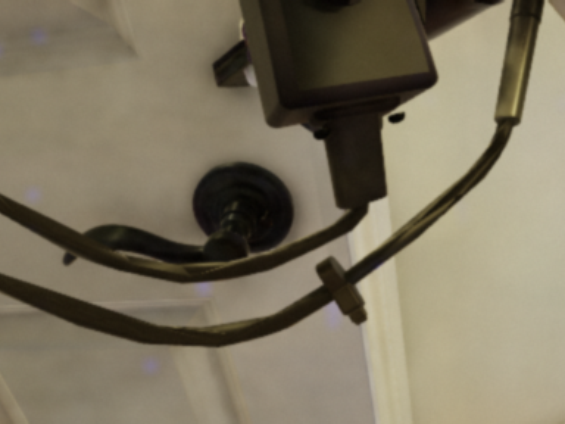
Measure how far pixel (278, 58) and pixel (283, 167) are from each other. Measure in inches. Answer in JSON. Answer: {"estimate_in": 9.4}
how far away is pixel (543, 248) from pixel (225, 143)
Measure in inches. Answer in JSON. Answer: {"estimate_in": 26.3}
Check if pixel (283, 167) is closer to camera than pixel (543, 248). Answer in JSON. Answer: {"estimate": true}
